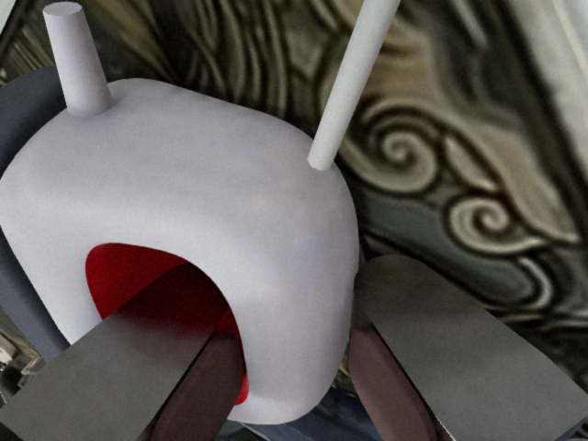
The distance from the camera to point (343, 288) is 0.103 metres.
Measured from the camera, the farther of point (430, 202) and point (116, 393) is point (430, 202).
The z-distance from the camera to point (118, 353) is 0.099 metres.
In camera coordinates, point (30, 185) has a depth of 0.090 metres.
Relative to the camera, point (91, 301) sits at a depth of 0.110 metres.
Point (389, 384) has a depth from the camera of 0.098 metres.
